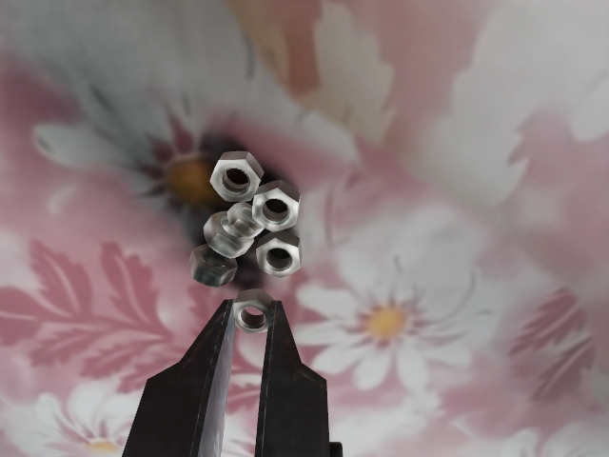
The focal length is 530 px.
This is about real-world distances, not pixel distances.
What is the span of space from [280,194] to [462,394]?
0.082 metres

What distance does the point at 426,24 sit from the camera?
0.337 feet

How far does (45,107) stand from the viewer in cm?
12.0

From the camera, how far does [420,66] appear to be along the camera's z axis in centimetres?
10.7

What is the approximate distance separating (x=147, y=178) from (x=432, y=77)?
2.70 inches

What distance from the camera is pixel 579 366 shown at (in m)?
0.142

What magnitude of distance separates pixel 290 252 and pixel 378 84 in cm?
4.3

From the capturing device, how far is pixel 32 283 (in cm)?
14.8

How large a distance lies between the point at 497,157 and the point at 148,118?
0.077m

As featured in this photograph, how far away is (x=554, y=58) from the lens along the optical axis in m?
0.103

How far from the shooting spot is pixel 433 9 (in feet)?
0.332

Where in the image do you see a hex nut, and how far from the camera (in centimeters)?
(245, 324), 13.4 centimeters

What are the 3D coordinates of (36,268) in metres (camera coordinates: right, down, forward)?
(-0.073, 0.011, 0.145)

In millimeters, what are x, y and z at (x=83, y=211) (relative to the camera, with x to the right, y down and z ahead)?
(-56, -4, 134)

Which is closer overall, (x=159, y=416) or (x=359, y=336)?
(x=159, y=416)

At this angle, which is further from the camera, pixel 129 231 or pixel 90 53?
pixel 129 231

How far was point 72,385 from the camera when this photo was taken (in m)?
0.168

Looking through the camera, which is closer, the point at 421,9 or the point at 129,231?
the point at 421,9
